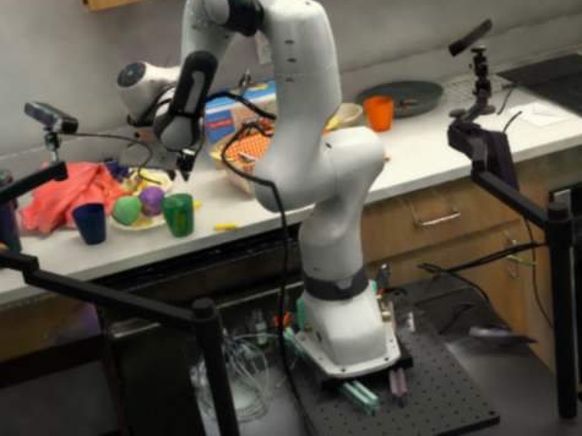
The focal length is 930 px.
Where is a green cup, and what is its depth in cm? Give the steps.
Position in the image: (183, 214)
Edge pixels: (176, 193), (176, 237)
Span in the image = 237 - 193 = 44 px
Physical span ≈ 10.5 cm
Depth = focal length × physical span / span in the image = 930 × 10.5 / 44 = 221.9 cm
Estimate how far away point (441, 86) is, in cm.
267.1
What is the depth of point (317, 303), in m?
1.68
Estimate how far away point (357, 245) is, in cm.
166.3
